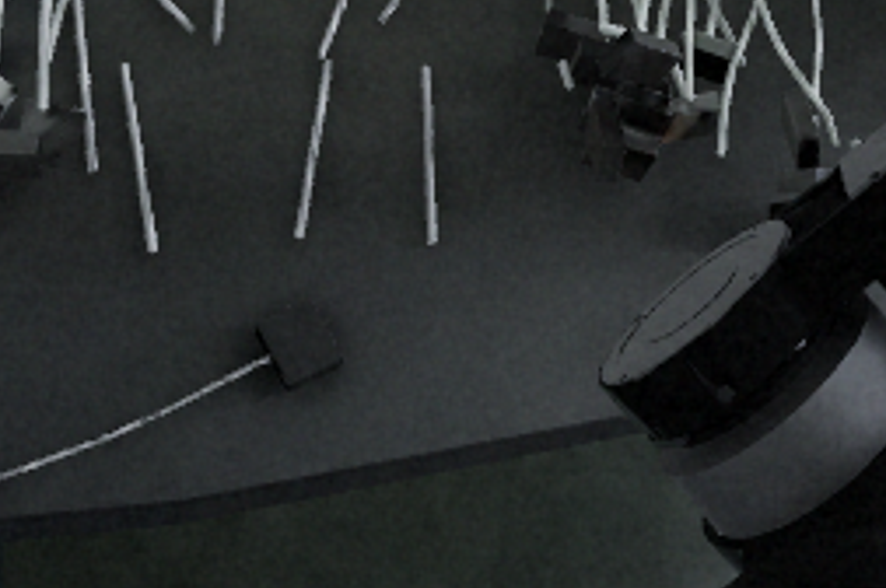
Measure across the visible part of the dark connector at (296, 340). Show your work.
Actual span ≈ 3.1 cm
Endpoints: (280, 311), (316, 377)
Span in the image = √((316 - 280)² + (377 - 311)²) = 75 px
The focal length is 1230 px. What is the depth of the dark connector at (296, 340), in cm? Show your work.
Distance from the camera = focal length × actual span / span in the image = 1230 × 3.1 / 75 = 50.8 cm
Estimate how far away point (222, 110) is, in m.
0.549
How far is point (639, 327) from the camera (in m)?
0.399
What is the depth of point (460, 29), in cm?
60.3
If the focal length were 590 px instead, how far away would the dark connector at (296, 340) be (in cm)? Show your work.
Distance from the camera = focal length × actual span / span in the image = 590 × 3.1 / 75 = 24.4 cm
